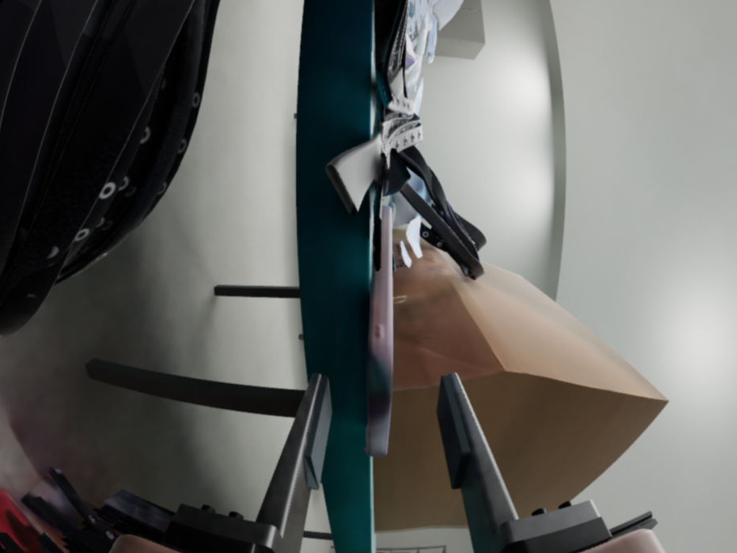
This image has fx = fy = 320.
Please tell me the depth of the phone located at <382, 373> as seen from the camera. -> 11.7 cm, roughly.
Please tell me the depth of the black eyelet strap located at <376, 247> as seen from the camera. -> 14.6 cm, roughly.
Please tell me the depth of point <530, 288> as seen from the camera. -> 60.5 cm, roughly.
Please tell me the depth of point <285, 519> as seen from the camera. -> 6.5 cm, roughly.
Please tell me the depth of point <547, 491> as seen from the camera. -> 36.0 cm, roughly.
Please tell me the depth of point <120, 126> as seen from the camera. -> 7.5 cm, roughly.
